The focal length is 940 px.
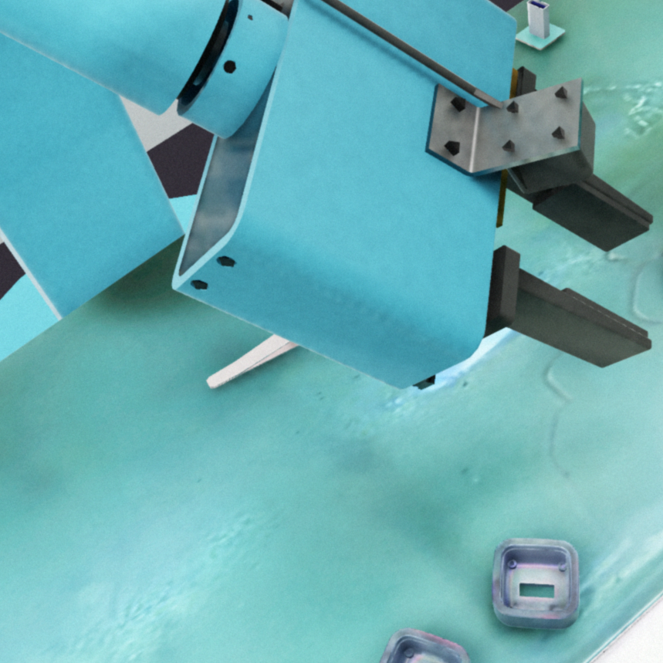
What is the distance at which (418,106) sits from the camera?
295 mm

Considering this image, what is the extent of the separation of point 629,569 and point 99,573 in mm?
219

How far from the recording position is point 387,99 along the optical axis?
288 mm

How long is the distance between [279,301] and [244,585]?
0.543 ft

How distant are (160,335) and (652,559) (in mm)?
262

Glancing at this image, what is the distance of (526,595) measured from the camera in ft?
1.176

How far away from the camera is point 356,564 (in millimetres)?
382

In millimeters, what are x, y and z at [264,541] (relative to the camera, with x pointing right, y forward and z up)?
(-29, 397, -89)

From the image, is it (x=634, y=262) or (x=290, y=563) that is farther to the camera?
(x=634, y=262)

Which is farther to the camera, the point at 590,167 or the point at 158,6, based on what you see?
the point at 590,167

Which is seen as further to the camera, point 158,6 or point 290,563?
point 290,563

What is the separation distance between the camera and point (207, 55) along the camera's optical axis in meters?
0.271

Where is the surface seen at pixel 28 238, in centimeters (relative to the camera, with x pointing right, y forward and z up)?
(-25.7, 79.6, 7.8)

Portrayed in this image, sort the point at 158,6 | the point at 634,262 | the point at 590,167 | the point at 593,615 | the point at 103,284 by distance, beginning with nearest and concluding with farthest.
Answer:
the point at 158,6
the point at 590,167
the point at 593,615
the point at 634,262
the point at 103,284

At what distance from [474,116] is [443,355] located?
0.081 metres

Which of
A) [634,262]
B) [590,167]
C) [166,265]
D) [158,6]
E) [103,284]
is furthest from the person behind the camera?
[103,284]

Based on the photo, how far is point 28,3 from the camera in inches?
9.84

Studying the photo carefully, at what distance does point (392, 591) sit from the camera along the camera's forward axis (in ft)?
1.217

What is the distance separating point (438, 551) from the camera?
378mm

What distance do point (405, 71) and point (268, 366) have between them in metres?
0.196

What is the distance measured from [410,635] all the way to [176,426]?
0.161 metres

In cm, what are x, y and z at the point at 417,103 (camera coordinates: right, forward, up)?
(2.7, 29.5, 7.1)

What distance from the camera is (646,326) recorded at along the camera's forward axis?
424 millimetres
